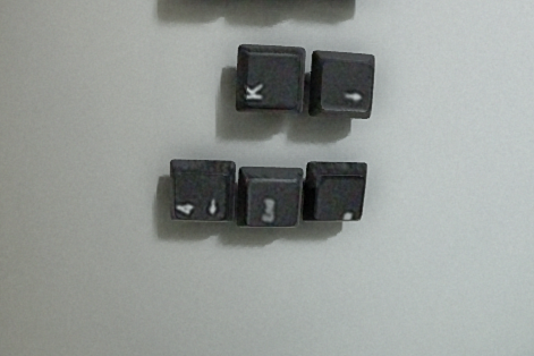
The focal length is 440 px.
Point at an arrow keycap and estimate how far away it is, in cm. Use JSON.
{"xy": [330, 87], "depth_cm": 11.1}
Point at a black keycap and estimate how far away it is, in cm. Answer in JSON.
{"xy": [257, 205], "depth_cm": 11.7}
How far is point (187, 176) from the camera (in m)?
0.11
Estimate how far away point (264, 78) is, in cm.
10.9
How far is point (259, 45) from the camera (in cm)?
11.1
